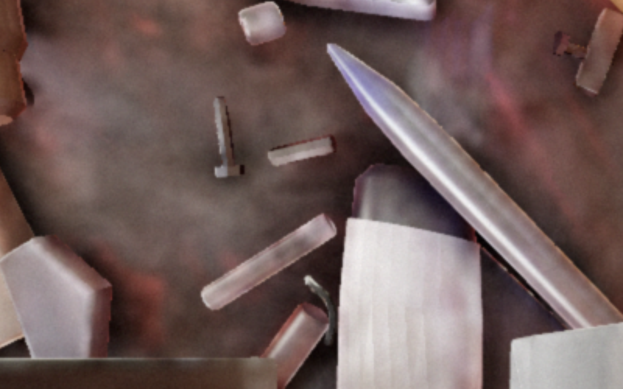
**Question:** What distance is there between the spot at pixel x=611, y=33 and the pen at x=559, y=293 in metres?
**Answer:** about 0.06 m

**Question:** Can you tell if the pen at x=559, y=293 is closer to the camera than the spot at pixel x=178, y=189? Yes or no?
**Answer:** yes

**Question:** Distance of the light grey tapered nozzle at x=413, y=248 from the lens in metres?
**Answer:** about 0.10 m

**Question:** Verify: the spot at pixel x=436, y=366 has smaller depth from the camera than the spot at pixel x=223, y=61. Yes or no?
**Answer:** yes

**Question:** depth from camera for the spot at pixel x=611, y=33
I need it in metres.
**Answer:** about 0.11 m

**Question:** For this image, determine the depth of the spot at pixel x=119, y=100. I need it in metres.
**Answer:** about 0.11 m

